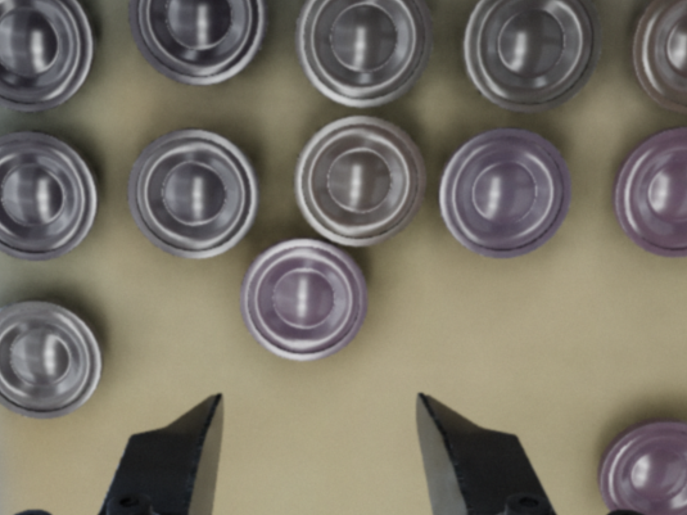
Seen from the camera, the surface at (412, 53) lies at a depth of 0.22 m.
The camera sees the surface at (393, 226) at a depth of 0.23 m.
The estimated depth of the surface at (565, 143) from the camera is 0.24 m.
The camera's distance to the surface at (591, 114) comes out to 0.23 m.
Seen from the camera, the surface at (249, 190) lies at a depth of 0.23 m.
